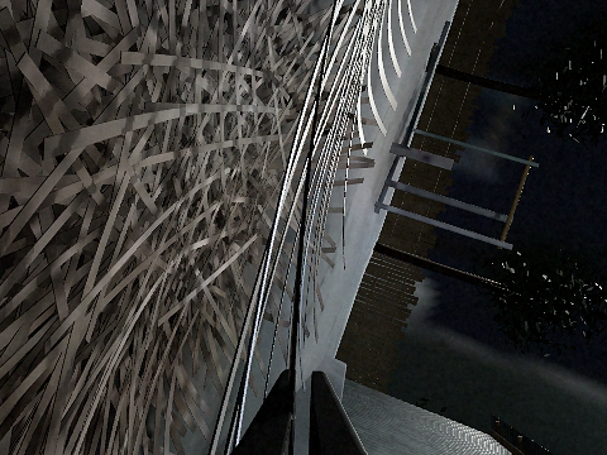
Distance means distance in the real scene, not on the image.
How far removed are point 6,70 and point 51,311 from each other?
0.212 metres

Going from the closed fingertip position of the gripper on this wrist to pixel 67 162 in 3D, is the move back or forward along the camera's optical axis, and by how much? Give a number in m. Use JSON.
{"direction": "forward", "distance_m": 0.110}

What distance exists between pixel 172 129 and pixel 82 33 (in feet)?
0.440

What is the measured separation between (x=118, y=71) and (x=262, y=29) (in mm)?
236

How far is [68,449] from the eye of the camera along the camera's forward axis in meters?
0.364

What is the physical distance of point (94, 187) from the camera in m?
0.260

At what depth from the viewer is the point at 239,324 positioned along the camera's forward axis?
67.3 cm

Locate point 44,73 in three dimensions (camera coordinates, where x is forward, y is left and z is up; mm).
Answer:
(210, 125, 74)

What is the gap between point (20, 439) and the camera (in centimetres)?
23.8

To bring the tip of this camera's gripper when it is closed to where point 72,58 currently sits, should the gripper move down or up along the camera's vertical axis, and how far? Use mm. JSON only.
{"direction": "up", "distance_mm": 123}

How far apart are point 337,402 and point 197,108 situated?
1.100ft

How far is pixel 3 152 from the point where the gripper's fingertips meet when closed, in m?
0.176

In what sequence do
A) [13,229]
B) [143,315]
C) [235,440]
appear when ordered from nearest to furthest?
1. [235,440]
2. [13,229]
3. [143,315]

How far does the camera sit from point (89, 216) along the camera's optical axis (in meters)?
0.268

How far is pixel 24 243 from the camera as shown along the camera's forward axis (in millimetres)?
277

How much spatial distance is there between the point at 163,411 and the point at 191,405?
5.0 cm

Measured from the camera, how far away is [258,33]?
0.464 meters

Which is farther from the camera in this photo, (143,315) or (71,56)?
(143,315)

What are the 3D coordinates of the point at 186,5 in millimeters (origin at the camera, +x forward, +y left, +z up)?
(318, 86, 162)

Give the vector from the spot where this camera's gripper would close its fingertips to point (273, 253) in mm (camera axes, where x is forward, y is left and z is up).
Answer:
(592, 48, -2)

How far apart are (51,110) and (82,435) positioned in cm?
19.2

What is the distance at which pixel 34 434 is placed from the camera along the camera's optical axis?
27.4cm

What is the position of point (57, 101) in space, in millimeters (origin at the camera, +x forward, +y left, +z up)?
(204, 115, 59)

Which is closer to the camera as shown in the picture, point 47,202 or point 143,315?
point 47,202

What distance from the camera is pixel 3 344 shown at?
22.4 cm

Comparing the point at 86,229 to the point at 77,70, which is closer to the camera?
the point at 77,70

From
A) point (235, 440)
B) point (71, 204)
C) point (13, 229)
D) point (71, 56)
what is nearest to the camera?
point (235, 440)
